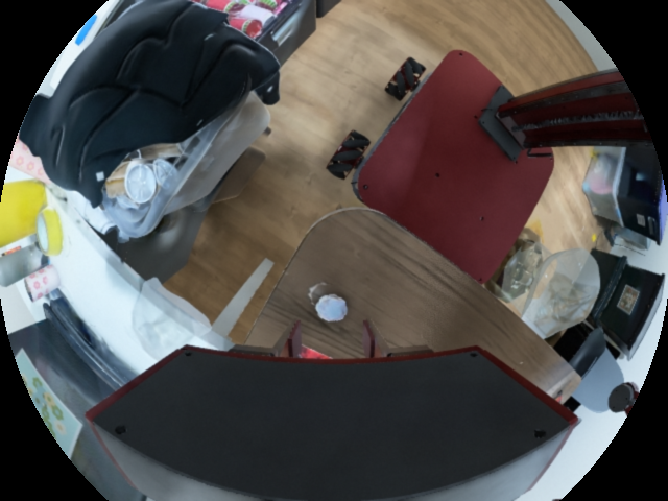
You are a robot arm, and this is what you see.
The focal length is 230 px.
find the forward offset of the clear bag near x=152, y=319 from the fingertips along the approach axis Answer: 7.0 centimetres
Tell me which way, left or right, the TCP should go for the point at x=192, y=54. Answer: left
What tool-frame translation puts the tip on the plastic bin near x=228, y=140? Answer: 21.6 centimetres left, 28.8 centimetres up, 22.9 centimetres forward
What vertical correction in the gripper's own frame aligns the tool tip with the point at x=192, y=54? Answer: 34.7 centimetres up
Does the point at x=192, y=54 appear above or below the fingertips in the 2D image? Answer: above
